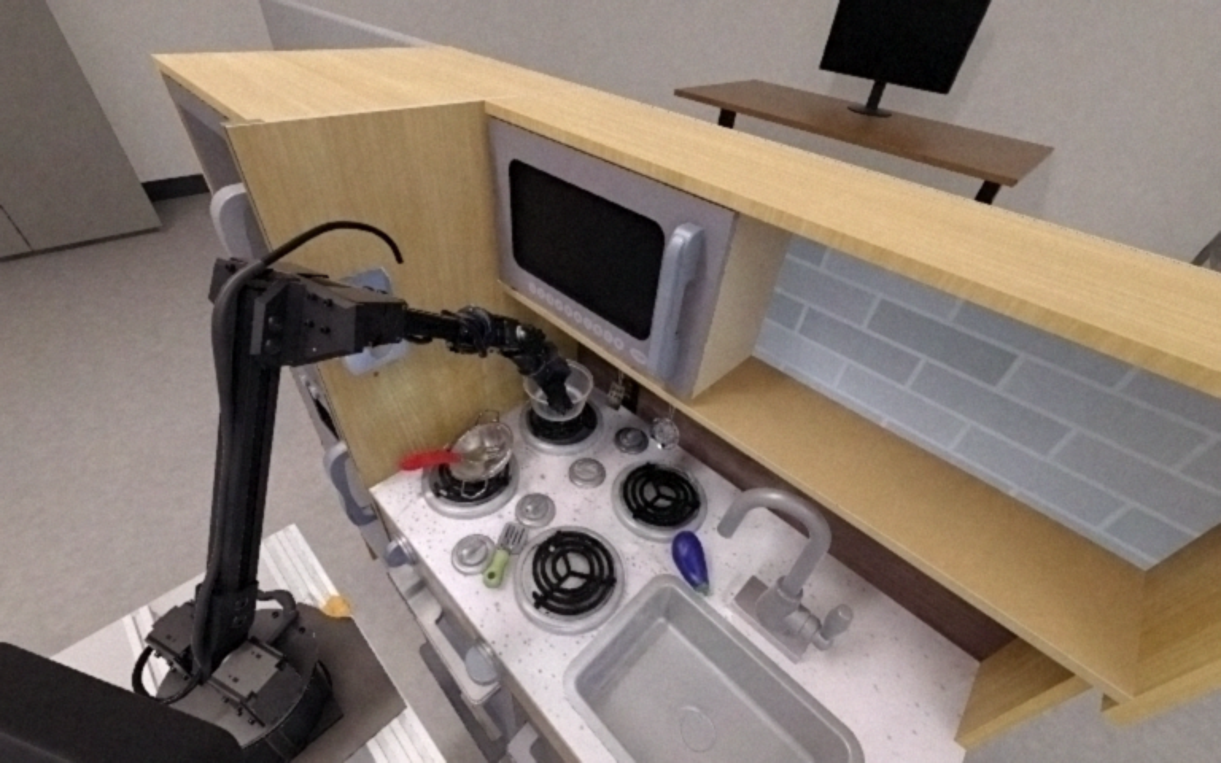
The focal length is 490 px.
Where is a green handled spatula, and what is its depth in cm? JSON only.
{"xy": [498, 566], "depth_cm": 57.8}
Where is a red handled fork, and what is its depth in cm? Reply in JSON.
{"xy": [420, 461], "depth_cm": 65.4}
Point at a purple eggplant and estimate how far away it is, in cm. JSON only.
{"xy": [693, 560], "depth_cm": 58.9}
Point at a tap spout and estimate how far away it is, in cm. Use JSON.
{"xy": [819, 528], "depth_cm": 45.2}
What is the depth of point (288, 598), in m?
0.40
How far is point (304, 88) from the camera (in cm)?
48.7
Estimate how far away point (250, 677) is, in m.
0.32
